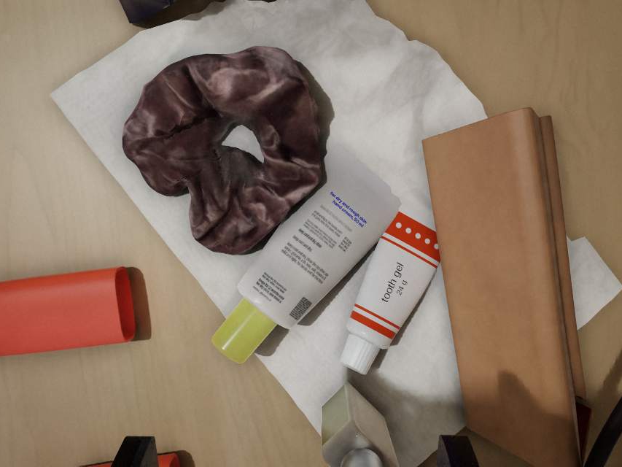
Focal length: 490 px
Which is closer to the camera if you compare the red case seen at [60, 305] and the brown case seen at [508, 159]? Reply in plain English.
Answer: The brown case is nearer.
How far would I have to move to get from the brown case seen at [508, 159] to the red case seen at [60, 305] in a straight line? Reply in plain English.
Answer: That's roughly 22.7 centimetres.
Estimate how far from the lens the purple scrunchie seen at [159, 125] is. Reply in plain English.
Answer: That's 24.2 centimetres.
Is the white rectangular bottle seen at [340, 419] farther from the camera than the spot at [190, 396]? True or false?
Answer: false
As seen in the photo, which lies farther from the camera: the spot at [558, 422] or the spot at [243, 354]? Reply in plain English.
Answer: The spot at [243, 354] is the more distant one.
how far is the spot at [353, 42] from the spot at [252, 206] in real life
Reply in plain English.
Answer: I'd say 10.1 centimetres.
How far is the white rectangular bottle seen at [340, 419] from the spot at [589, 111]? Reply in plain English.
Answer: I'd say 20.9 centimetres.
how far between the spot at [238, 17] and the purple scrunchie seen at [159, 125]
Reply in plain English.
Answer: 6.9 centimetres
